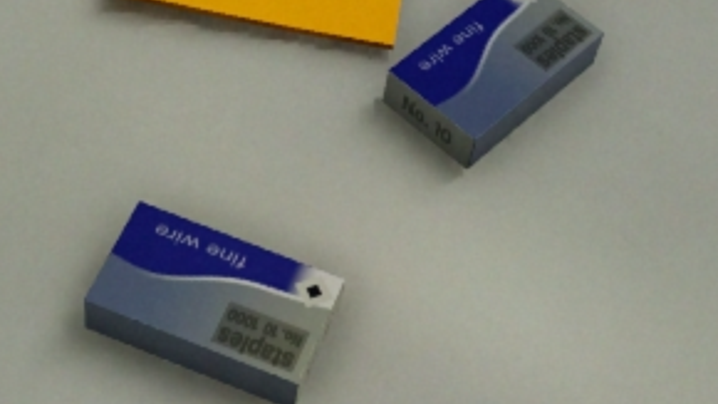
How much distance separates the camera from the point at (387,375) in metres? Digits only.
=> 0.372
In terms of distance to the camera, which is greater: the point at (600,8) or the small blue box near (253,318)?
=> point at (600,8)
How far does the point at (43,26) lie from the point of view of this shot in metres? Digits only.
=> 0.417
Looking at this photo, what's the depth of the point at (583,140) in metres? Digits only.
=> 0.416
